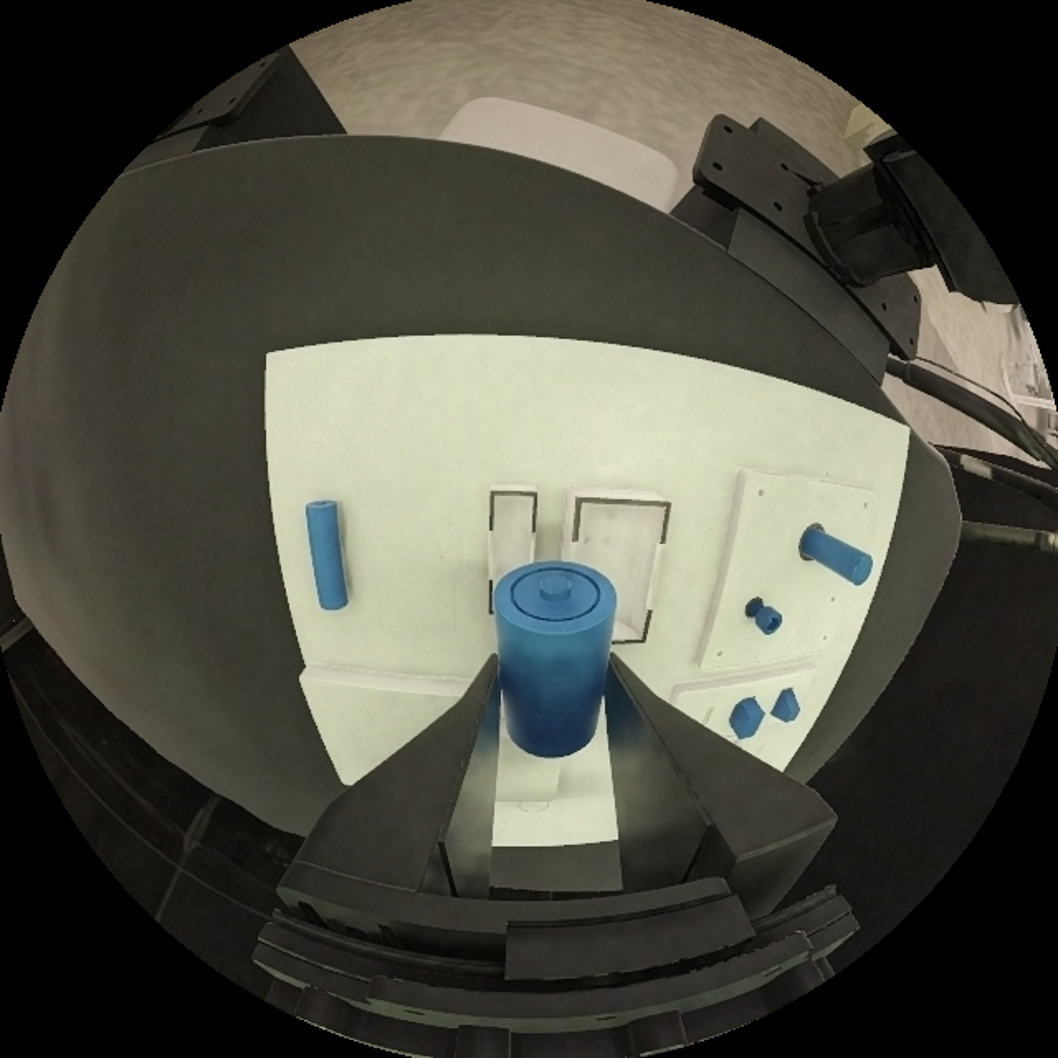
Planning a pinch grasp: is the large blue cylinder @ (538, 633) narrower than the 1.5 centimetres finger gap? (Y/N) N.
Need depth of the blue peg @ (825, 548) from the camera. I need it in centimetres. Close to 14.4 centimetres.
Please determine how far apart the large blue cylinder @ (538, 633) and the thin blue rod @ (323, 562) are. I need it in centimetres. I get 11.3 centimetres.
